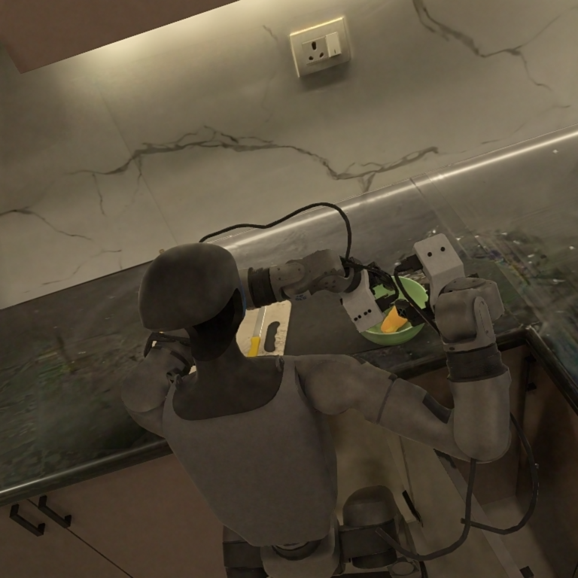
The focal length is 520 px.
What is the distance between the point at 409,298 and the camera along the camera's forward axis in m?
0.696

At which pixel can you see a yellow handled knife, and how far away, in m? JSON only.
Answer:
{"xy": [260, 321], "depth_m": 1.117}

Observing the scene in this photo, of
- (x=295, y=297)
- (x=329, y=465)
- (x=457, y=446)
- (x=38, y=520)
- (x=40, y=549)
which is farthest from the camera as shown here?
(x=40, y=549)

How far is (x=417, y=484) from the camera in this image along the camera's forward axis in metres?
1.198

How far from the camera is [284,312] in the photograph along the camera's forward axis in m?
1.123

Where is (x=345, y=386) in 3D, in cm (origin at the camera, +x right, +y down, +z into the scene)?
(7.1, 12.1, 64.9)

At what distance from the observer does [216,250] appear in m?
0.632

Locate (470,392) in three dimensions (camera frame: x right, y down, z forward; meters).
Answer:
(0.207, 0.118, 0.595)

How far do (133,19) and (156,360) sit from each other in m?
0.475

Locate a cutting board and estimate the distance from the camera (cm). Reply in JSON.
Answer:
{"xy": [274, 310], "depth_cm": 113.6}

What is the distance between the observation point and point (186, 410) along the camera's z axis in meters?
0.667

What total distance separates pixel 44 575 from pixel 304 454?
976mm

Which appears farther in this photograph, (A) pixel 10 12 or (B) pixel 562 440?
(B) pixel 562 440

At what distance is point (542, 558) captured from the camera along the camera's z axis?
142.1 centimetres

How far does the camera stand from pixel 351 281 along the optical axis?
2.724 ft

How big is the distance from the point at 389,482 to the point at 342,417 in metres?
0.275

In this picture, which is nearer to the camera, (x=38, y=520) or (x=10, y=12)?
(x=10, y=12)

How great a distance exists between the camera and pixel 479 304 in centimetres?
59.5

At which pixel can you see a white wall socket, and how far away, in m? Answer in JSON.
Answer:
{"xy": [311, 50], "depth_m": 1.104}

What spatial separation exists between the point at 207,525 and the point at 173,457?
31.4cm
